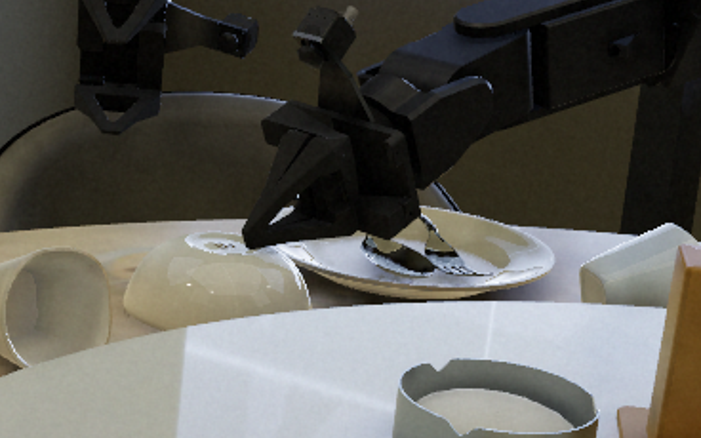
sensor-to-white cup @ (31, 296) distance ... 1.17m.
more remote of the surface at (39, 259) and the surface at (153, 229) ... The surface at (153, 229).
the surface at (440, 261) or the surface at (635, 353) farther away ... The surface at (440, 261).
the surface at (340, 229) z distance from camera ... 1.27m.
